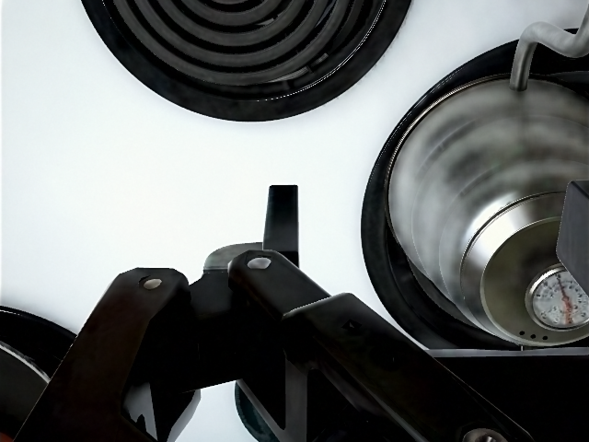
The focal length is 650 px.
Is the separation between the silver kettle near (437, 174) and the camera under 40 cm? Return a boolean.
True
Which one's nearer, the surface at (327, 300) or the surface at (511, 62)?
surface at (327, 300)
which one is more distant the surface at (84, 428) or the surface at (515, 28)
surface at (515, 28)
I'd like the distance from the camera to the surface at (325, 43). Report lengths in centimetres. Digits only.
36.5
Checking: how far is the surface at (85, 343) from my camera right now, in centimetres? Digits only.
9.8
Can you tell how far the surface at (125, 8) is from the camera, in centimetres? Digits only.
35.8
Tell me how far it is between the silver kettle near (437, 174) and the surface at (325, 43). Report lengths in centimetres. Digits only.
9.7
